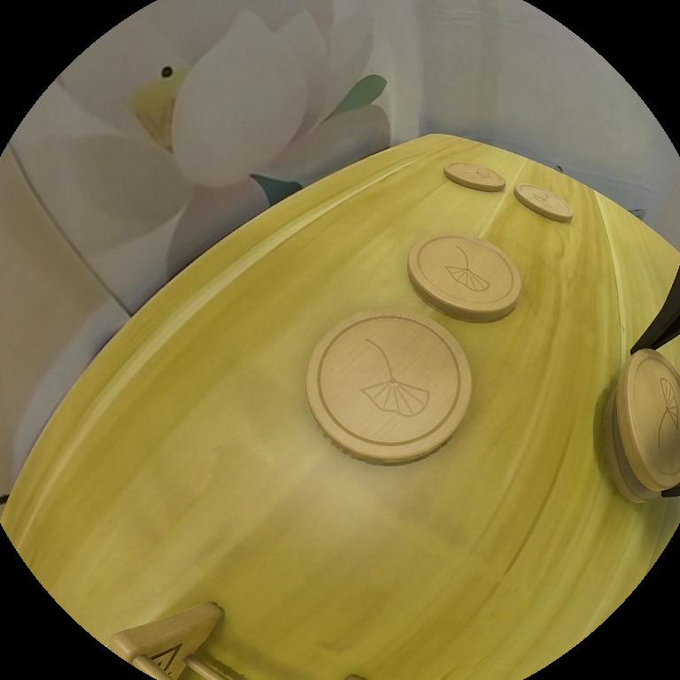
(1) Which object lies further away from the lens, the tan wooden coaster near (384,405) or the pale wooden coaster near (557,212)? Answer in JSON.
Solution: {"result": "pale wooden coaster"}
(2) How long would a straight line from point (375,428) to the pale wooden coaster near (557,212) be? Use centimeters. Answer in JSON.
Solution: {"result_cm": 28.7}
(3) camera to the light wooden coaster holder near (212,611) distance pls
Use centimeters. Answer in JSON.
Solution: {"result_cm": 6.0}
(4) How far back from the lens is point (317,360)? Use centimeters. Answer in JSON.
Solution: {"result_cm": 12.4}
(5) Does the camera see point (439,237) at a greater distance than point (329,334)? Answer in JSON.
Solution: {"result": true}
